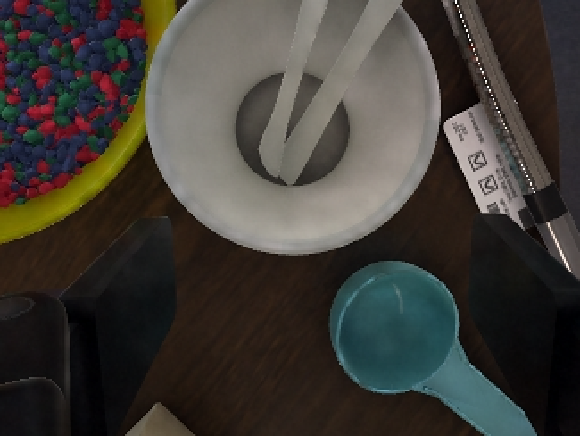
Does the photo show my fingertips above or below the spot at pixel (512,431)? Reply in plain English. In the photo, the fingertips are above the spot at pixel (512,431).
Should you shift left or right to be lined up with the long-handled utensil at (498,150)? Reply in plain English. Right, as far as I can tell.
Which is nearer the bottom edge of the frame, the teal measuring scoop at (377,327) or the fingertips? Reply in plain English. The teal measuring scoop at (377,327) is closer to the bottom edge than the fingertips.
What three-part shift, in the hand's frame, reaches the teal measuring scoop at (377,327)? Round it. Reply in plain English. It's 3 cm right, 10 cm down and 14 cm forward.
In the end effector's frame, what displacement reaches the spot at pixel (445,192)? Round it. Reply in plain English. Using the gripper's own axes, the move from the fingertips to the spot at pixel (445,192) is 7 cm right, 3 cm down and 16 cm forward.
